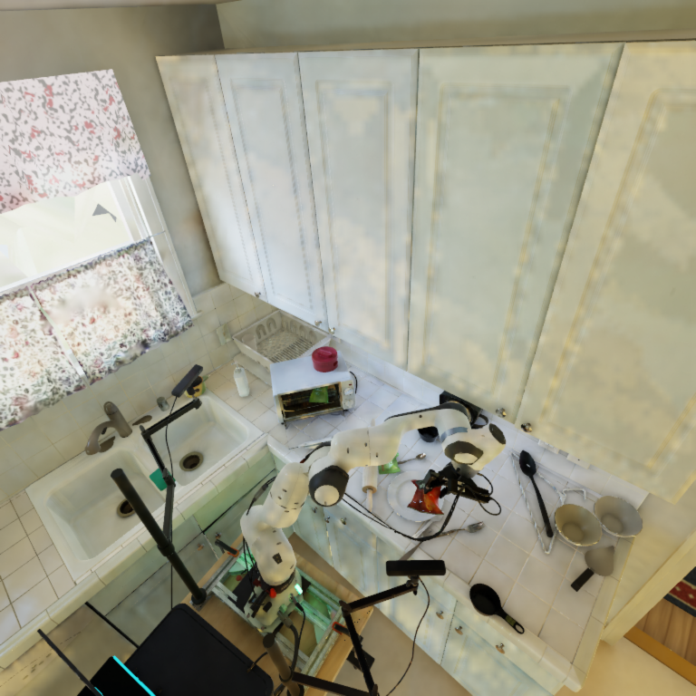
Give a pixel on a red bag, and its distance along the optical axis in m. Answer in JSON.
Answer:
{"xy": [430, 499], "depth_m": 1.346}

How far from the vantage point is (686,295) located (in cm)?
75.2

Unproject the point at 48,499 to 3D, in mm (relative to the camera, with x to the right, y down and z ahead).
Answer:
(-1228, 622, 1672)

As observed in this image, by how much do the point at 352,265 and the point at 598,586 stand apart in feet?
4.22

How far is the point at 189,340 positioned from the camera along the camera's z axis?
2.05m

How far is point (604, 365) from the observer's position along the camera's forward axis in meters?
0.92

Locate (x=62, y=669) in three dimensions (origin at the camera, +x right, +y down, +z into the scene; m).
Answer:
(-1.002, 1.129, 1.433)

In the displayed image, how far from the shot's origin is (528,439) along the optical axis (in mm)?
1618

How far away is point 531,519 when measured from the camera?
1470 mm

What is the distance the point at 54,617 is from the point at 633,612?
2186 mm

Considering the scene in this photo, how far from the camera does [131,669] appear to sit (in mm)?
1197

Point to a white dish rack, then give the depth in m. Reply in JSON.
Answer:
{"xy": [246, 339], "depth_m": 2.266}

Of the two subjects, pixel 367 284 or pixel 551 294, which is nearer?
pixel 551 294

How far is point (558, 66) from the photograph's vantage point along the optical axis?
712 millimetres

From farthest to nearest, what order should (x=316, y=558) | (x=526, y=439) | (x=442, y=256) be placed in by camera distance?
(x=316, y=558)
(x=526, y=439)
(x=442, y=256)

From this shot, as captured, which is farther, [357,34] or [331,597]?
[331,597]

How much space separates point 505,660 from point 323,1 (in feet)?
7.20

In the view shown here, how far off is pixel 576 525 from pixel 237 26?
2.23m

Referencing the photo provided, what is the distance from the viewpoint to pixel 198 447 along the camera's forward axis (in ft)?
6.82
